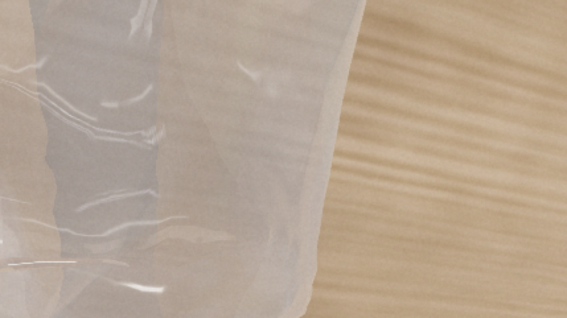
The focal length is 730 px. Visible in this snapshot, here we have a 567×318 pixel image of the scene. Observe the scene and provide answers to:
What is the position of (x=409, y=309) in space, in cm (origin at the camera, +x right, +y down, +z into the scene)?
(3.4, 4.1, 20.4)

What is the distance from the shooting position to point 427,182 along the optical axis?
0.182 metres

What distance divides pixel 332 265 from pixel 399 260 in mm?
19

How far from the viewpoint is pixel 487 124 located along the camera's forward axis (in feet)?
0.587

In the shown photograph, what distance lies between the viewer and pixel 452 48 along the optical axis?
16.4cm

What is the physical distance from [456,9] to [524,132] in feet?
0.138

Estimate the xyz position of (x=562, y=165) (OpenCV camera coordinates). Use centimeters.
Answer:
(7.2, 0.2, 19.5)

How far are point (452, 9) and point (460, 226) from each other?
61 mm

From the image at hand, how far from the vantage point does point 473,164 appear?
184 millimetres

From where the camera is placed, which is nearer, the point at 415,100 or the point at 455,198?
the point at 415,100

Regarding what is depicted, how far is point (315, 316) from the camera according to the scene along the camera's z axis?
7.60 inches

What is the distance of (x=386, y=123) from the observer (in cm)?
16.8

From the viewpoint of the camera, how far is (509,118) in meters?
0.180

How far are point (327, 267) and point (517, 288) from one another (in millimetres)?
64

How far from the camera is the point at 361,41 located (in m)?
0.155

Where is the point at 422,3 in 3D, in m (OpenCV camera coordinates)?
(0.029, -0.032, 0.155)

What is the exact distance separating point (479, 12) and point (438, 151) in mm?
34

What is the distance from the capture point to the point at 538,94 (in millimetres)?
180

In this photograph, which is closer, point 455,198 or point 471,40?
point 471,40
